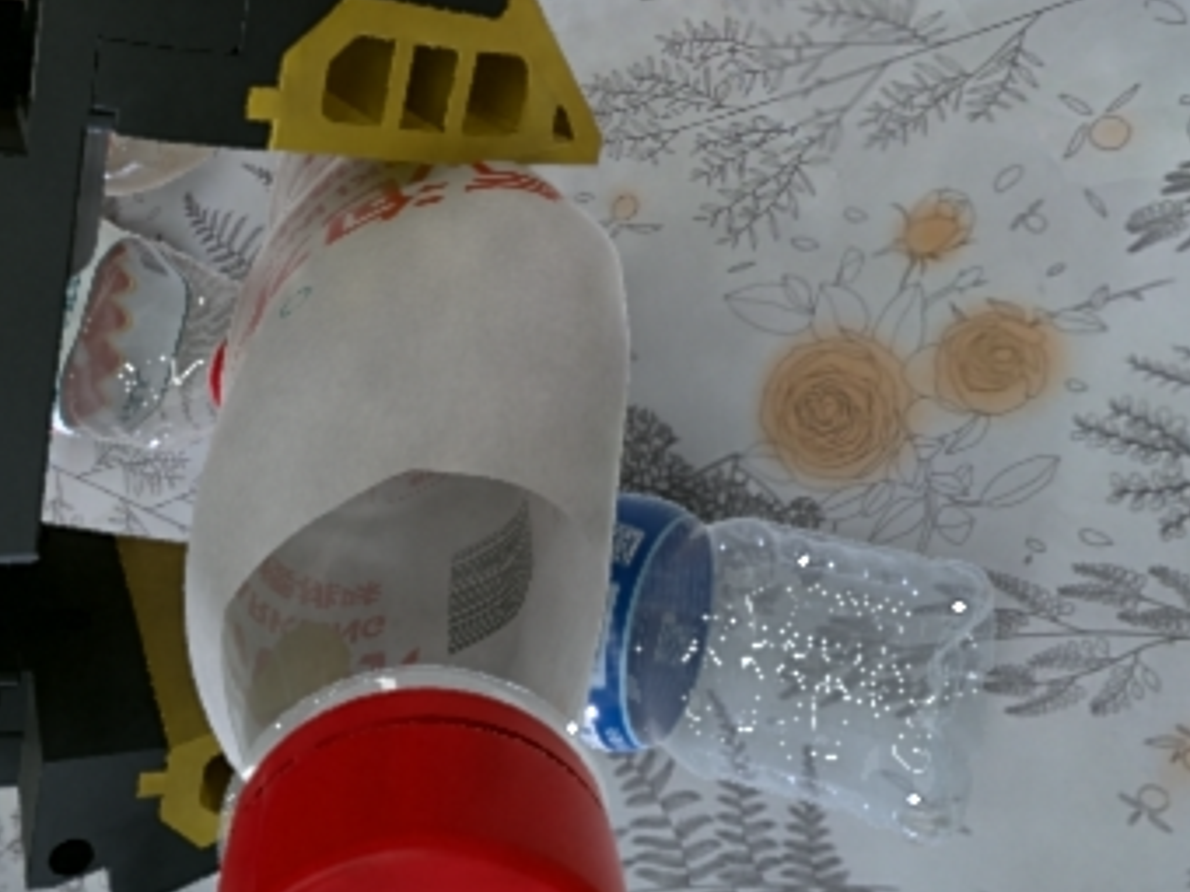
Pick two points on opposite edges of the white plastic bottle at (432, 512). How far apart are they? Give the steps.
Actual size ≈ 4.4 cm
Edges: (196, 503), (615, 519)
Size in the image = √((615 - 196)² + (519 - 503)²) = 419 px
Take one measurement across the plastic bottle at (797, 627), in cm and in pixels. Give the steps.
Actual size ≈ 6.0 cm
Edges: (764, 789), (818, 532)
Size in the image = √((818 - 764)² + (789 - 532)²) = 263 px
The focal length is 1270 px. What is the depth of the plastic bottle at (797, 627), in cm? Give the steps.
Distance from the camera = focal length × actual size / size in the image = 1270 × 6.0 / 263 = 29.0 cm
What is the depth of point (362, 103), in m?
0.16
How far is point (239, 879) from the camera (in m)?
0.08
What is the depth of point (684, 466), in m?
0.36
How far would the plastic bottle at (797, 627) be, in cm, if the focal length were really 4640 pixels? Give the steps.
Distance from the camera = focal length × actual size / size in the image = 4640 × 6.0 / 263 = 105.9 cm
